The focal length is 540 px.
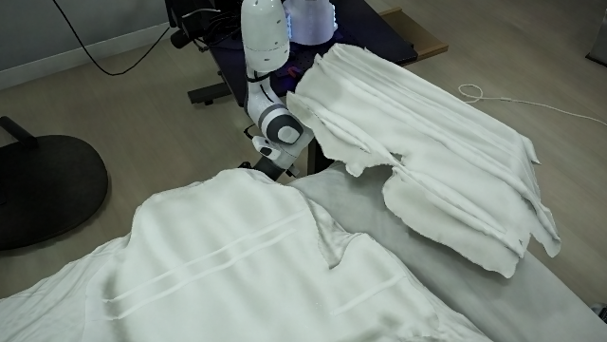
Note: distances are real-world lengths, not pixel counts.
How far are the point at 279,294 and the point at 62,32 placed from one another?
7.470 ft

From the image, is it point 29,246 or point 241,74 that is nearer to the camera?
point 241,74

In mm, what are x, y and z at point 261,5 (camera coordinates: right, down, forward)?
(-93, -363, 1175)

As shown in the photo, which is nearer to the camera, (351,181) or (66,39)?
(351,181)

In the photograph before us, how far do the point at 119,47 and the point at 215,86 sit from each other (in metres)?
0.72

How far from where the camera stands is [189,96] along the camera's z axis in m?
2.62

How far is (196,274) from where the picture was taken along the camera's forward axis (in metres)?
1.14

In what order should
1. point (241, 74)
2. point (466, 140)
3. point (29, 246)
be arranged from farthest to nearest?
point (29, 246), point (241, 74), point (466, 140)

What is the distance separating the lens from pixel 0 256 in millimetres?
2085

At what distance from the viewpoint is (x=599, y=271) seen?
202.9 centimetres

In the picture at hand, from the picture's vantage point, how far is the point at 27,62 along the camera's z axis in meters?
2.78

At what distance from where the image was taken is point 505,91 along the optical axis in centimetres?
276.7

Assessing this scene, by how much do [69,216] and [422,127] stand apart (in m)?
1.51

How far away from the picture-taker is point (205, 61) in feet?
9.70

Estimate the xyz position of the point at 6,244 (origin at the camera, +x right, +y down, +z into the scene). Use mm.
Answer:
(-1130, 279, 2038)

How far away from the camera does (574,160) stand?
2.43 m

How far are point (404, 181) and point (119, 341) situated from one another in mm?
680
